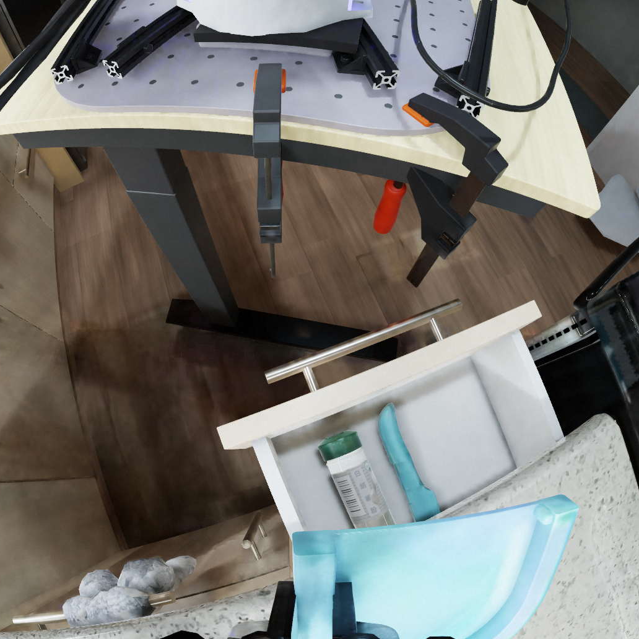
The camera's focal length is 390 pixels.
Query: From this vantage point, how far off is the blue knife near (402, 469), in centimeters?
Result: 36.6 cm, roughly.
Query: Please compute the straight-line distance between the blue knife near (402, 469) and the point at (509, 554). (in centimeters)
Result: Estimated: 24.4 cm.
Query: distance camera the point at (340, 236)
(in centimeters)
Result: I'd say 127.1 cm.
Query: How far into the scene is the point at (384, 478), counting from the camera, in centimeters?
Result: The camera is 37.2 cm from the point at (384, 478).
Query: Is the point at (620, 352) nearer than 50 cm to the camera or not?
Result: Yes
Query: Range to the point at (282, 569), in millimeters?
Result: 360 mm.
